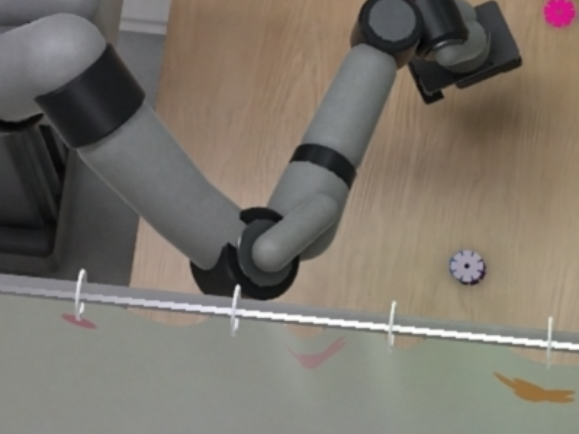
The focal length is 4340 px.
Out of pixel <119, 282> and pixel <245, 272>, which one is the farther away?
Pixel <119, 282>.
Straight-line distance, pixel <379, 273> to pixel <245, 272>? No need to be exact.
0.4 m.
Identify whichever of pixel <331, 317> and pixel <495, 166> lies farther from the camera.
Pixel <495, 166>.
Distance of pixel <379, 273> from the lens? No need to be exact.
4.4 m.
